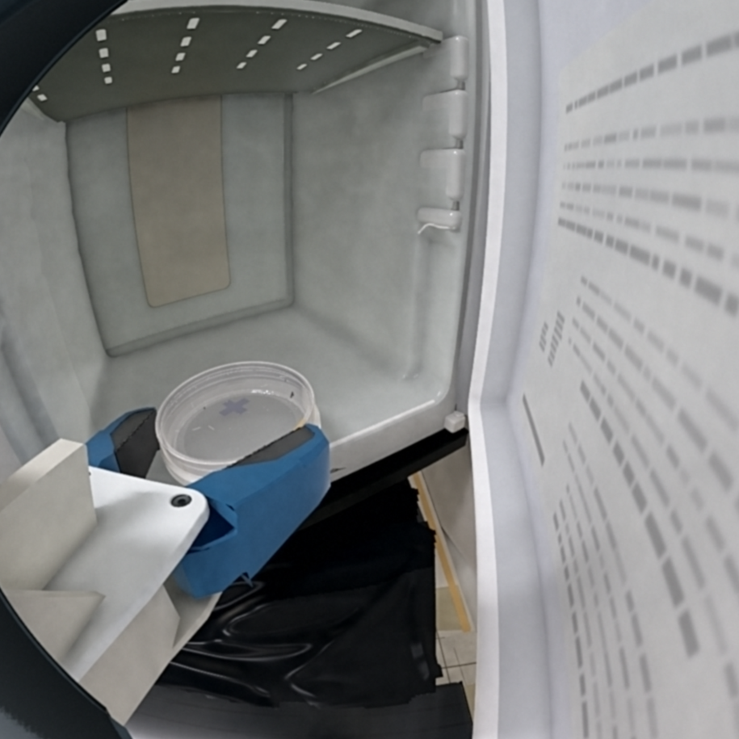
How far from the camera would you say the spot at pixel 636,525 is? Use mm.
about 64 mm

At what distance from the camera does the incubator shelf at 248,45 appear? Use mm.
about 164 mm

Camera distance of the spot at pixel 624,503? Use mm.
about 72 mm

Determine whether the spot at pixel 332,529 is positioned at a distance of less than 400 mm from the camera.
yep

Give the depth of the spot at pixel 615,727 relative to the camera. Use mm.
about 41 mm

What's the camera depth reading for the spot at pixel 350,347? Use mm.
about 340 mm

